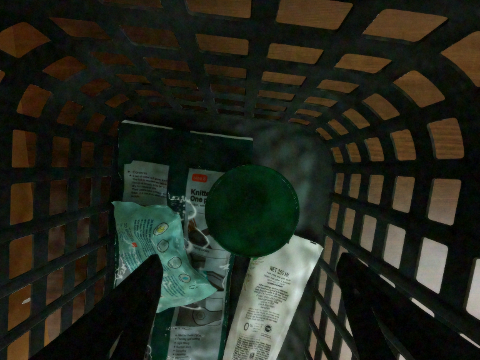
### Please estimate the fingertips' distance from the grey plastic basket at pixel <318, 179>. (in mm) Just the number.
150

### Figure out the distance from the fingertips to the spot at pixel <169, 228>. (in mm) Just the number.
102

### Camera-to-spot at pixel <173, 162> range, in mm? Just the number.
202

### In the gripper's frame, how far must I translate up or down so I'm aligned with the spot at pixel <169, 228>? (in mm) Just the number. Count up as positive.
-40

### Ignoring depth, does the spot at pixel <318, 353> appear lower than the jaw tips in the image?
yes

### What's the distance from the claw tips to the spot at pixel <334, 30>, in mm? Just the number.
109

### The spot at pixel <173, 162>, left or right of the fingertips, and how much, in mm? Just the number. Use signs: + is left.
+76

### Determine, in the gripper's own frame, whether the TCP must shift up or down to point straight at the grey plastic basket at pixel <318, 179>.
down

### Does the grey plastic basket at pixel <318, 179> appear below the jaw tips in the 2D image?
no

